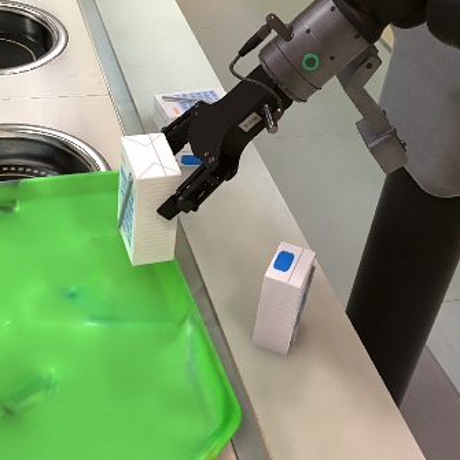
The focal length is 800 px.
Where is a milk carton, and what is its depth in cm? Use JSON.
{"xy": [139, 181], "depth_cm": 67.5}
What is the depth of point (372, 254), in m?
1.119
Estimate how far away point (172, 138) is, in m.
0.739
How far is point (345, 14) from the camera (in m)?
0.619
